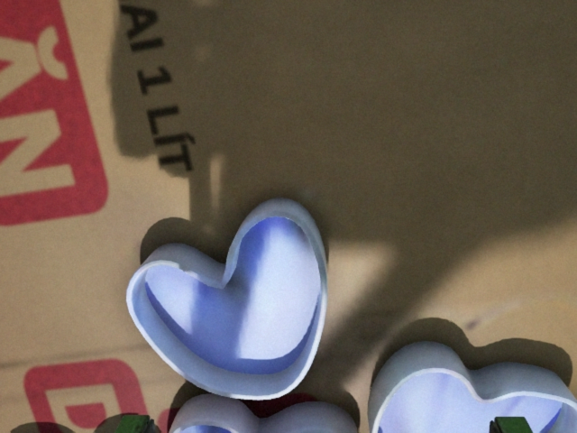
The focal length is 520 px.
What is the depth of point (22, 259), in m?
0.213
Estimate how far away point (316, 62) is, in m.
0.185
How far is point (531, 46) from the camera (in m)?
0.179
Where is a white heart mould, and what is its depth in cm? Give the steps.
Location: (208, 306)
Edges: (154, 349), (327, 275)
Size in pixels = √((327 - 154)² + (349 - 275)²) = 188 px
Real size ≈ 7.3 cm
Distance from the camera = focal length · real size / size in pixels = 520 · 7.3 / 188 = 20.2 cm
